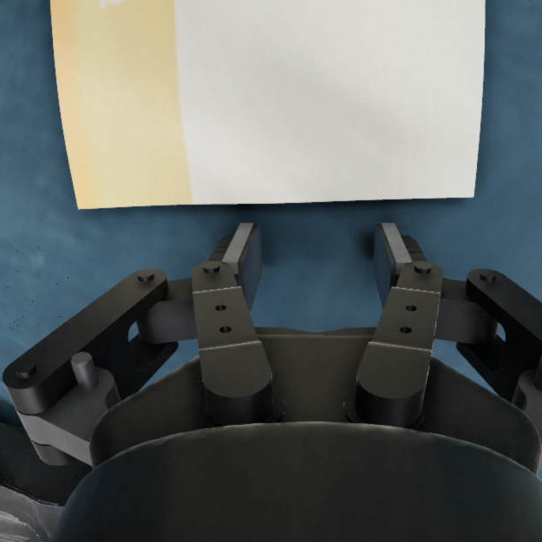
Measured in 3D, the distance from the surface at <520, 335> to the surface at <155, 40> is 14 cm.
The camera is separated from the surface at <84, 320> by 11 cm.
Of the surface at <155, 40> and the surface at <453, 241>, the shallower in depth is the surface at <155, 40>.
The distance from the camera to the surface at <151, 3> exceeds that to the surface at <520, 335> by 4 cm.
